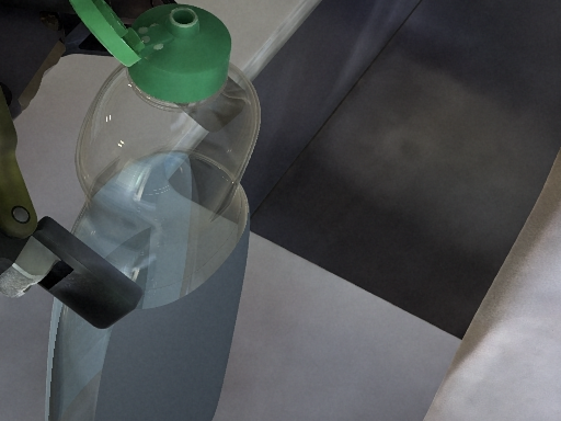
In terms of distance from the camera, does the surface at x=368, y=323 exceed the surface at x=308, y=110? Return a boolean.
false

I'd like the distance from the camera to the surface at x=556, y=318. Say it as you would aloud.
four hundred forty-nine millimetres

Need depth of the surface at x=348, y=86 from the camera. Say it as you would aloud.
nine hundred eighty-three millimetres

Between the surface at x=556, y=318 and the surface at x=335, y=249, what's the distance? Say it as you would aloud.
four hundred sixty millimetres

how much behind the surface at x=506, y=303 is the surface at x=335, y=249
Say it as you would aloud.
four hundred fifty-five millimetres

